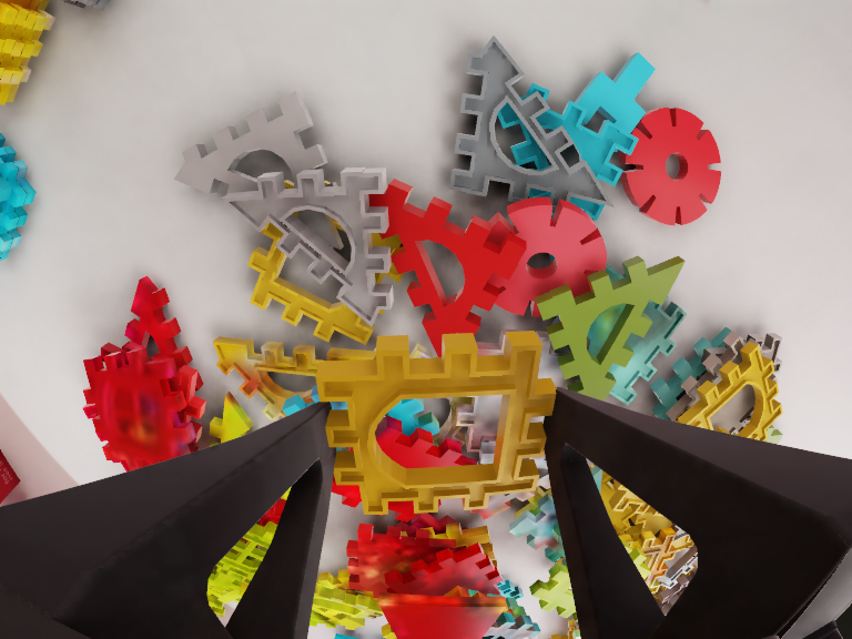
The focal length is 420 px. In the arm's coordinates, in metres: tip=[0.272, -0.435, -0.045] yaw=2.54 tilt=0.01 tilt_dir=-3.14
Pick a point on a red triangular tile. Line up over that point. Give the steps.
Red triangular tile: at (449, 313)
Spot straight below the gripper: (434, 331)
Offset right in the image ≈ 0.006 m
Offset up in the image ≈ 0.008 m
Image right, in the arm's axes = (cos(yaw), sin(yaw)) = (cos(2.54), sin(2.54)) = (-0.824, 0.566)
Image up, in the arm's axes = (-sin(yaw), cos(yaw)) = (-0.566, -0.824)
Move = offset right × image right + offset up × image up = 0.006 × (-0.824, 0.566) + 0.008 × (-0.566, -0.824) = (-0.009, -0.003) m
Target = tip + move = (0.272, -0.435) + (-0.009, -0.003) = (0.263, -0.438) m
Distance to move = √((-0.009)² + (-0.003)²) = 0.009 m
Lined up already (within 0.02 m)? 0.009 < 0.02, so yes
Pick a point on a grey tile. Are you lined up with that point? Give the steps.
Grey tile: at (345, 198)
Spot straight below the gripper: (434, 331)
Offset right in the image ≈ -0.026 m
Offset up in the image ≈ 0.047 m
Image right, in the arm's axes = (cos(yaw), sin(yaw)) = (cos(2.54), sin(2.54)) = (-0.824, 0.566)
Image up, in the arm's axes = (-sin(yaw), cos(yaw)) = (-0.566, -0.824)
Move = offset right × image right + offset up × image up = -0.026 × (-0.824, 0.566) + 0.047 × (-0.566, -0.824) = (-0.005, -0.053) m
Target = tip + move = (0.272, -0.435) + (-0.005, -0.053) = (0.267, -0.488) m
Distance to move = √((-0.005)² + (-0.053)²) = 0.053 m
Lined up (within 0.02 m)? 0.053 ≥ 0.02, so no
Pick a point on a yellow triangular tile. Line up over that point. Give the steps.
Yellow triangular tile: at (251, 364)
Spot straight below the gripper: (434, 331)
Offset right in the image ≈ -0.071 m
Offset up in the image ≈ -0.016 m
Image right, in the arm's axes = (cos(yaw), sin(yaw)) = (cos(2.54), sin(2.54)) = (-0.824, 0.566)
Image up, in the arm's axes = (-sin(yaw), cos(yaw)) = (-0.566, -0.824)
Move = offset right × image right + offset up × image up = -0.071 × (-0.824, 0.566) + (-0.016) × (-0.566, -0.824) = (0.068, -0.027) m
Target = tip + move = (0.272, -0.435) + (0.068, -0.027) = (0.340, -0.462) m
Distance to move = √(0.068² + (-0.027)²) = 0.073 m
Lined up already (within 0.02 m)? 0.073 ≥ 0.02, so no
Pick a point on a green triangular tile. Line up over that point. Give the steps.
Green triangular tile: at (577, 321)
Spot straight below the gripper: (434, 331)
Offset right in the image ≈ 0.048 m
Offset up in the image ≈ 0.008 m
Image right, in the arm's axes = (cos(yaw), sin(yaw)) = (cos(2.54), sin(2.54)) = (-0.824, 0.566)
Image up, in the arm's axes = (-sin(yaw), cos(yaw)) = (-0.566, -0.824)
Move = offset right × image right + offset up × image up = 0.048 × (-0.824, 0.566) + 0.008 × (-0.566, -0.824) = (-0.044, 0.021) m
Target = tip + move = (0.272, -0.435) + (-0.044, 0.021) = (0.228, -0.414) m
Distance to move = √((-0.044)² + 0.021²) = 0.049 m
Lined up already (within 0.02 m)? 0.049 ≥ 0.02, so no
